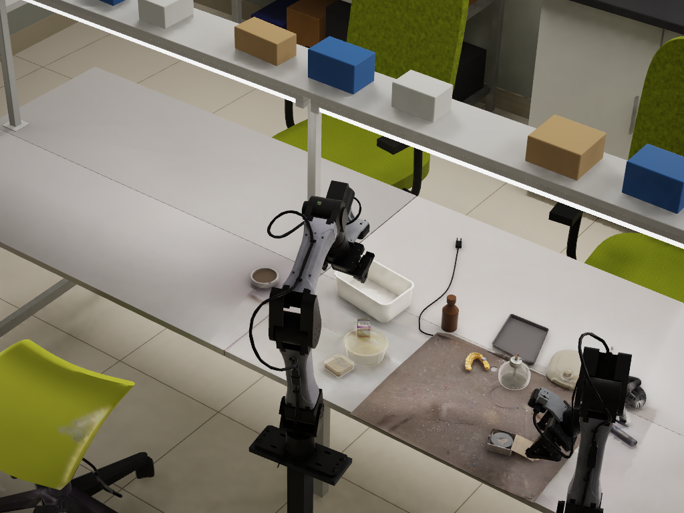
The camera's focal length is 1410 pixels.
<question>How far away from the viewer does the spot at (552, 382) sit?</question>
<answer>3.25 m</answer>
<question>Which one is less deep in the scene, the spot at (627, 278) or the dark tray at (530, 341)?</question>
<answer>the dark tray at (530, 341)</answer>
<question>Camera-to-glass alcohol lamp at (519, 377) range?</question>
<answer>3.21 m</answer>
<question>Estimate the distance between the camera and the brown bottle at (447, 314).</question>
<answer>3.37 m</answer>
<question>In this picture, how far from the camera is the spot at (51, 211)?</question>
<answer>3.78 m</answer>
